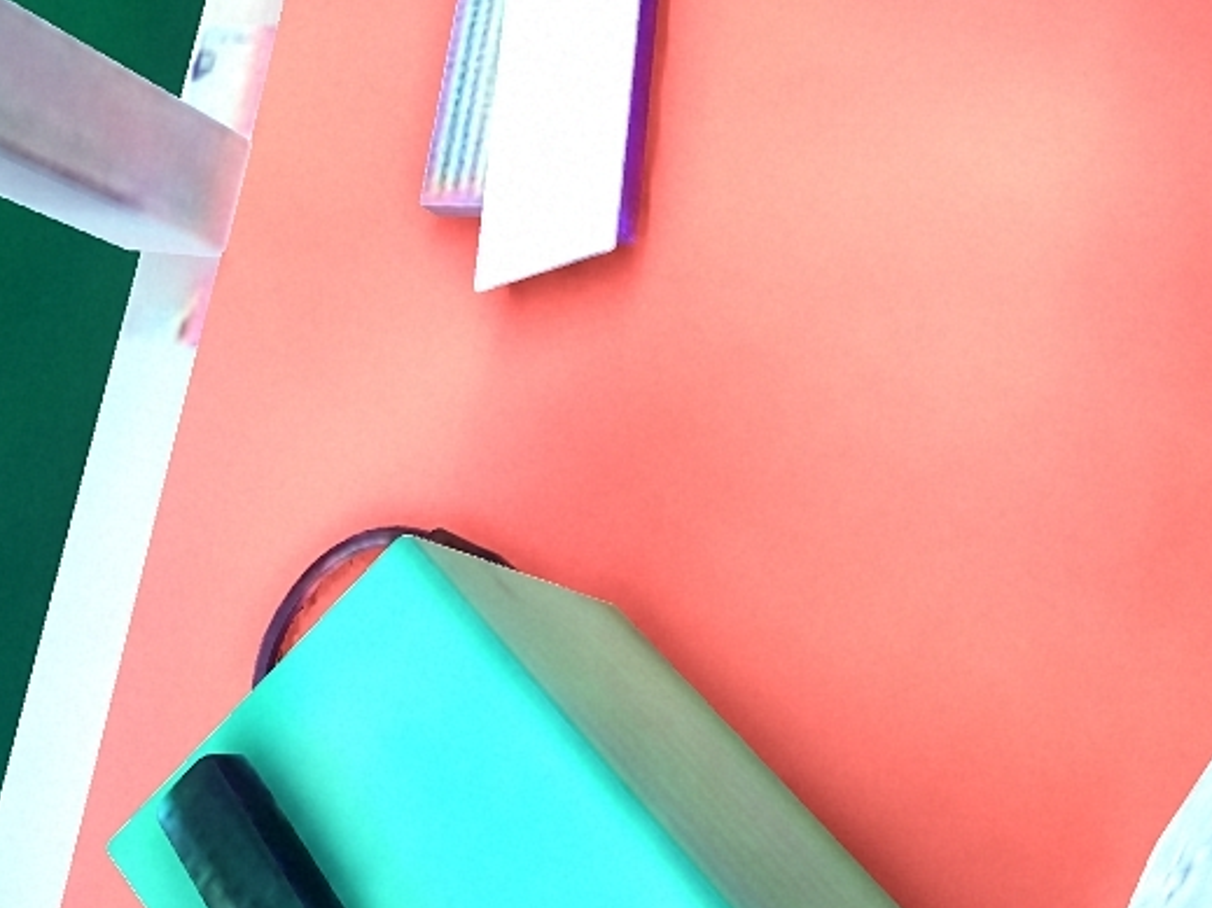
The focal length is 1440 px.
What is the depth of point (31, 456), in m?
0.41
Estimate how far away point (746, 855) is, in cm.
22.5
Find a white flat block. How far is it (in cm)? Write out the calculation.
Position in the image: (575, 22)
Endpoints: (497, 74), (648, 90)
Apparent size = sqrt((648 - 497)**2 + (90 - 74)**2) = 152 px
Actual size ~ 3.5 cm
Distance from the camera = focal length * actual size / apparent size = 1440 * 3.5 / 152 = 33.2 cm
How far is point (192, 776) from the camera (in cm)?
23.2
